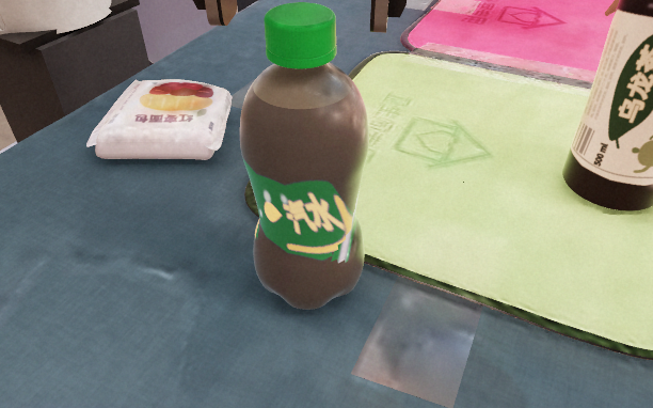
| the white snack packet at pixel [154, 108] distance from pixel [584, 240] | 12.9 in. |
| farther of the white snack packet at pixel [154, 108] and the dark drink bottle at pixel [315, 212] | The white snack packet. |
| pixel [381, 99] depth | 18.9 in. |
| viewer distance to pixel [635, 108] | 12.3 in. |
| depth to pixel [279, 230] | 10.5 in. |
